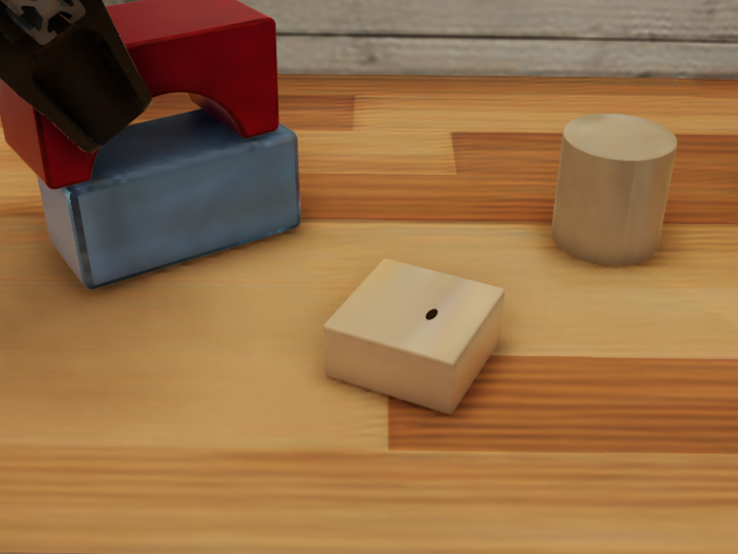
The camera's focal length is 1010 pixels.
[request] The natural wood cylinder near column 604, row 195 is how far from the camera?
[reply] 24.5 centimetres
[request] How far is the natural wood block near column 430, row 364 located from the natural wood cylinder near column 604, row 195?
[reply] 7.3 centimetres
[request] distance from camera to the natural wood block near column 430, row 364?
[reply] 20.0 centimetres
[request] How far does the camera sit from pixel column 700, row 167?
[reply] 30.3 centimetres
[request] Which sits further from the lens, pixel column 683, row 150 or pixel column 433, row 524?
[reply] pixel column 683, row 150
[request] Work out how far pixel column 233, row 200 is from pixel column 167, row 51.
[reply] 4.3 centimetres
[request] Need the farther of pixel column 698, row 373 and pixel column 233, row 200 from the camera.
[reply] pixel column 233, row 200
